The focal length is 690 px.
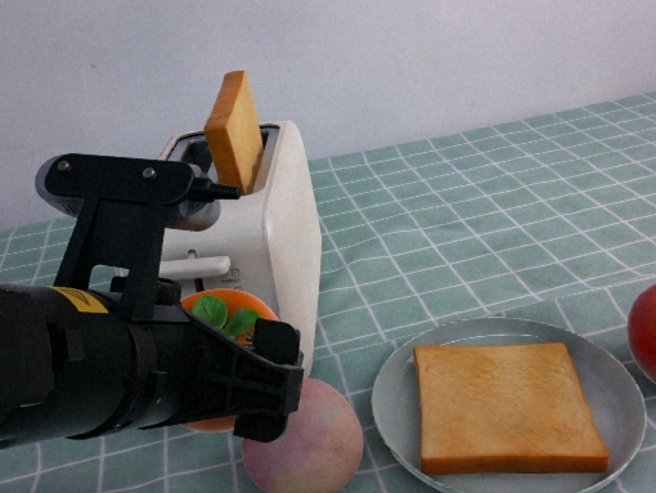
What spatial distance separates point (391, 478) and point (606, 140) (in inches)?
23.53

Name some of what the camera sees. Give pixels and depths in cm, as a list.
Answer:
- toasted bread [480, 424]: 45.9 cm

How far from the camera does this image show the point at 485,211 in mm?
760

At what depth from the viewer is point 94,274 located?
74.6 cm

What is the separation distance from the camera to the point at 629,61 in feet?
3.280

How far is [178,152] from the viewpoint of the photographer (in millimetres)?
585

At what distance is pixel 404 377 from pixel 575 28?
2.128ft

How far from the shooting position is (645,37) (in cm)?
98.9

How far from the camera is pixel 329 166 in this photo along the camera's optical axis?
906 mm

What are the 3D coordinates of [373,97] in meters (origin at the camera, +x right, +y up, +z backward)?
(0.062, 0.201, -0.931)

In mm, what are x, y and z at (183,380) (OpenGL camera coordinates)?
(-63, -58, -298)

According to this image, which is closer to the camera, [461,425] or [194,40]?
[461,425]

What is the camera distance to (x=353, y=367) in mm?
546

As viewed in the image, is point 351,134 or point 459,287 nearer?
point 459,287

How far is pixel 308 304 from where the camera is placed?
0.518 meters

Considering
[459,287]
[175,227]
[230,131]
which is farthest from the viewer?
[459,287]

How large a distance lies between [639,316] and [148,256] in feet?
1.169

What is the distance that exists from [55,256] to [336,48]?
43.3 centimetres
